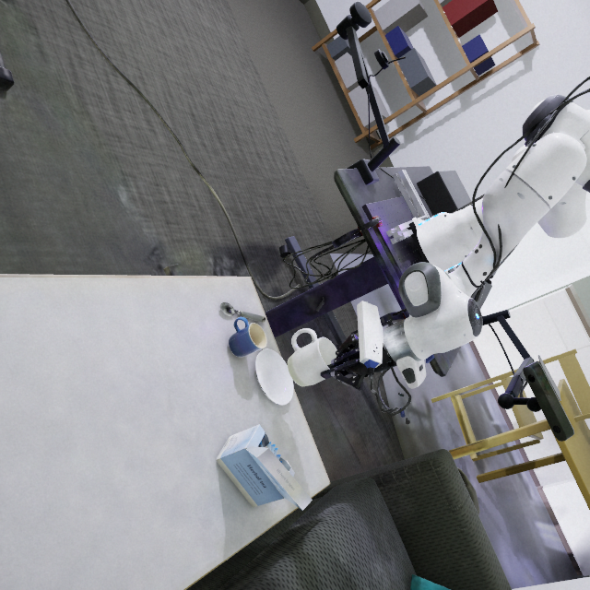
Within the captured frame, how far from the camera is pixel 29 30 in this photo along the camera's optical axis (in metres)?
1.80

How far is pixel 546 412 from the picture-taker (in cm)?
119.9

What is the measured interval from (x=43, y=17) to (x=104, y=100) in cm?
32.8

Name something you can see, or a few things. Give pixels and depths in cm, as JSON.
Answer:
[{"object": "blue mug", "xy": [247, 342], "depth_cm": 118.3}, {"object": "white plate", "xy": [274, 367], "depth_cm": 131.5}, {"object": "box", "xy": [256, 462], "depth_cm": 99.8}, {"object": "white mug", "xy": [319, 357], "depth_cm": 116.6}]

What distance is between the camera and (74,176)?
1.68m

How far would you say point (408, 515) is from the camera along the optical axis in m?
1.52

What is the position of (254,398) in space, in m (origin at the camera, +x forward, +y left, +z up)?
(1.212, 0.090, -0.232)

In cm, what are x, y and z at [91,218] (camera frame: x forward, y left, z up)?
(166.7, 62.7, 23.7)

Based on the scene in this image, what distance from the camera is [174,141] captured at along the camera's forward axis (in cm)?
223.5

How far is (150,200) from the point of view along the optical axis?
1941 millimetres

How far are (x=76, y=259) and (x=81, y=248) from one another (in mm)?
49

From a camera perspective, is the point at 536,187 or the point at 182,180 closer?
the point at 536,187

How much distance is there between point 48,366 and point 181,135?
1.67m

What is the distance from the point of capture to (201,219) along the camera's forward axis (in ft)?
7.06

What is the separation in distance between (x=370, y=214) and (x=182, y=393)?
677 millimetres

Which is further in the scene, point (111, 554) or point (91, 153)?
point (91, 153)

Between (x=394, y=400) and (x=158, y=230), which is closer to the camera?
(x=158, y=230)

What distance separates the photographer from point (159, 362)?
1021mm
